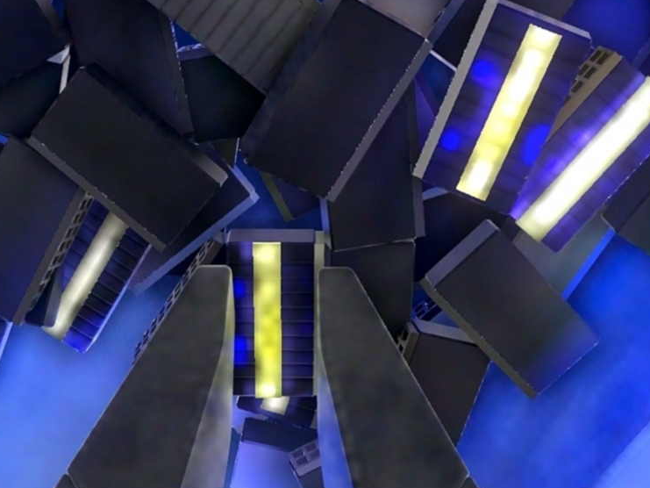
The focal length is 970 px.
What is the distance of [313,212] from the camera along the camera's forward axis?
136mm

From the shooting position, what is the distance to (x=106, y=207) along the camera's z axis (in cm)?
11.9

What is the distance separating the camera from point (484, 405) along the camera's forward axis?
0.14 meters

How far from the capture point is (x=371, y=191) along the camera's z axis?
118 mm

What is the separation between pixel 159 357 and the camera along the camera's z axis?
100 millimetres

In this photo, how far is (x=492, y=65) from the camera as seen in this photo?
0.347 feet

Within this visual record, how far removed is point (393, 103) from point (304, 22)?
1.4cm

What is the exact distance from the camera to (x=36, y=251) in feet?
0.40

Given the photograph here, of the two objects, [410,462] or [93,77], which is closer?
[410,462]

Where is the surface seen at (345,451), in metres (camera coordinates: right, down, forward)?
(0.002, 0.019, 0.091)

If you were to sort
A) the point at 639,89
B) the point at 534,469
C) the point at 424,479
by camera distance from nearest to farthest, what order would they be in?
the point at 424,479
the point at 639,89
the point at 534,469

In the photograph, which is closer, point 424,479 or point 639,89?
point 424,479

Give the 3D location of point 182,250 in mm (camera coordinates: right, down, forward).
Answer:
(-19, 1, 130)

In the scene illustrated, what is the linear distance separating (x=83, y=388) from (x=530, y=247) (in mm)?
68

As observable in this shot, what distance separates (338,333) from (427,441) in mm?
18

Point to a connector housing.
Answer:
[451,333]

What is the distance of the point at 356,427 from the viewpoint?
93 millimetres
